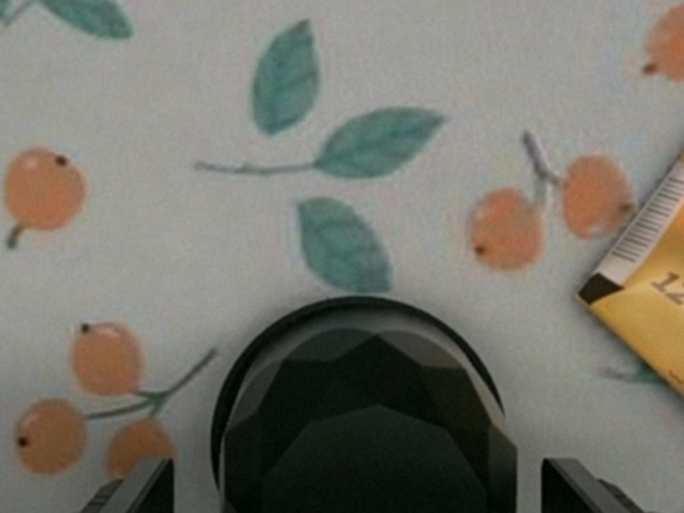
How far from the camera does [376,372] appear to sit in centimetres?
17.1

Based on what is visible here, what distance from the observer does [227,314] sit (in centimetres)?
23.3

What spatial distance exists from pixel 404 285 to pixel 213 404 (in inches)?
2.69

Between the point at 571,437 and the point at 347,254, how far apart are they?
87 millimetres

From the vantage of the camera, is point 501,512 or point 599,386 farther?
point 599,386

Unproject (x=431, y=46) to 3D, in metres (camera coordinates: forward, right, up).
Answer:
(0.229, 0.027, 0.063)

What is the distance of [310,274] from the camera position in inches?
9.16

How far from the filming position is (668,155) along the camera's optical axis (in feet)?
0.76

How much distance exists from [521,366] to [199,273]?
101mm

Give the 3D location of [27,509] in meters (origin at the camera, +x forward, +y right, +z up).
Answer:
(0.235, -0.095, -0.076)

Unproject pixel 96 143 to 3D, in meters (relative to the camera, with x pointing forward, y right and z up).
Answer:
(0.229, -0.074, 0.034)

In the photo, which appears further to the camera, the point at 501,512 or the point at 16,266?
the point at 16,266

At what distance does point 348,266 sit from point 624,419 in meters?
0.10

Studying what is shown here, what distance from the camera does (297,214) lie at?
232 mm

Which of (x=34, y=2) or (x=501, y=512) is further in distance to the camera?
(x=34, y=2)

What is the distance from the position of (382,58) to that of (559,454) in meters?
0.13

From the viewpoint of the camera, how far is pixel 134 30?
0.23 metres

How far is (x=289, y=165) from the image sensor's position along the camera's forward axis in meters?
0.23

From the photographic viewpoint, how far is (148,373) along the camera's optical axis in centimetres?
23.4

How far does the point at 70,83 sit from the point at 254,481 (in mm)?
133

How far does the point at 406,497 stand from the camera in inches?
6.52
